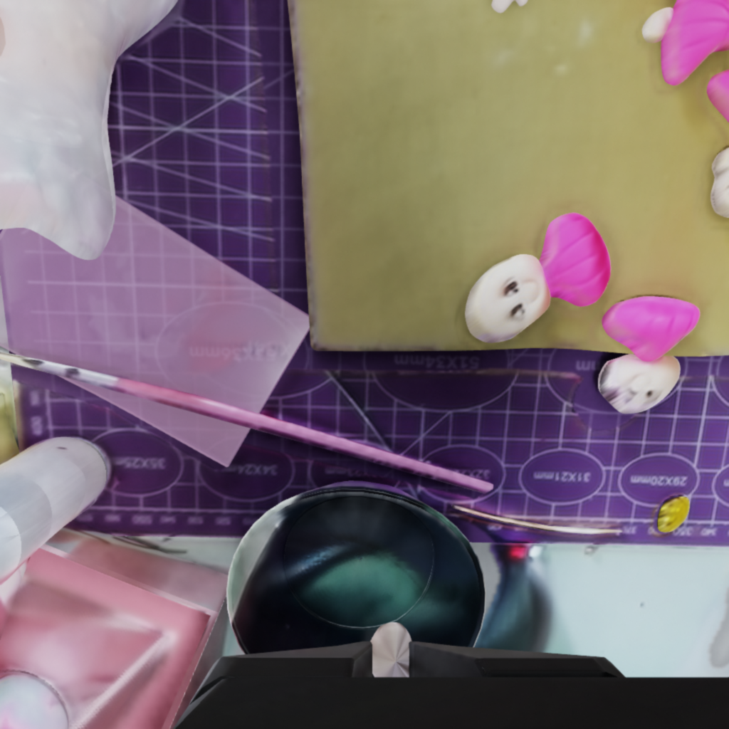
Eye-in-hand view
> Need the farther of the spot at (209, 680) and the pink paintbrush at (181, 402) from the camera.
pink paintbrush at (181, 402)
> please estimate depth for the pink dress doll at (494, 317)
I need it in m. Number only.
0.158
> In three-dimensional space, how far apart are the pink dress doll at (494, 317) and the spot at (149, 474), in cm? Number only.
13.4
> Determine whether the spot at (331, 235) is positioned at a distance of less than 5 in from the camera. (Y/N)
N
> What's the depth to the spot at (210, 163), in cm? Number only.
16.4
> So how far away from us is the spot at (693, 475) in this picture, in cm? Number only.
18.5
